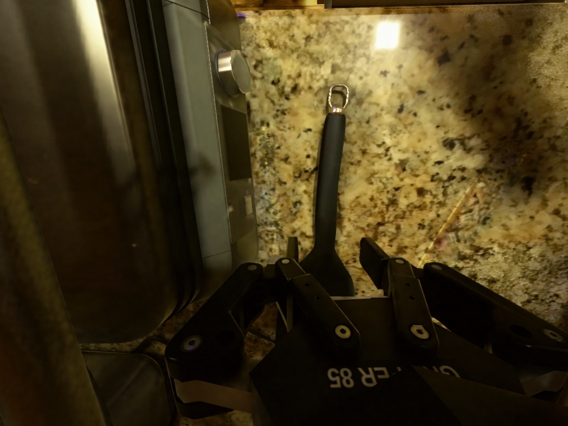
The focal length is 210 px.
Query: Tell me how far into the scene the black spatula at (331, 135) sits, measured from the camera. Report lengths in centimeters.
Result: Approximately 21.0 centimeters.
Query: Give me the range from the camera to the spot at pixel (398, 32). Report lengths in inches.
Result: Approximately 7.6 inches.
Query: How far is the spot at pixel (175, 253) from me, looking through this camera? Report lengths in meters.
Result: Approximately 0.166 meters.
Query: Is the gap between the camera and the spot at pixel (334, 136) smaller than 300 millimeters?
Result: Yep.
